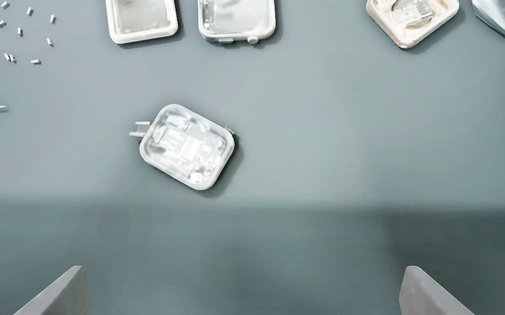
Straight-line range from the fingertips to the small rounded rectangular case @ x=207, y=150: 12.8 centimeters.
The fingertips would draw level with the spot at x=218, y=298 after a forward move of 8.6 centimeters.
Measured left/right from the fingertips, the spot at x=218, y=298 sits 1.7 centimeters to the left.
